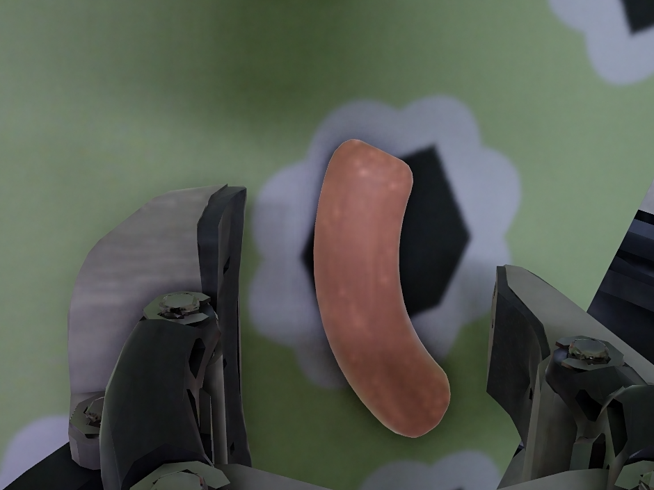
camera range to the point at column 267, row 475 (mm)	73
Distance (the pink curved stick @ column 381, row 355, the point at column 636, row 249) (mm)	421
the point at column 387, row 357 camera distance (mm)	159
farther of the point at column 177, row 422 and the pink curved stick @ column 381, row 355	pink curved stick @ column 381, row 355
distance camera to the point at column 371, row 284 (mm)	154
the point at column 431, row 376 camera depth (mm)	165
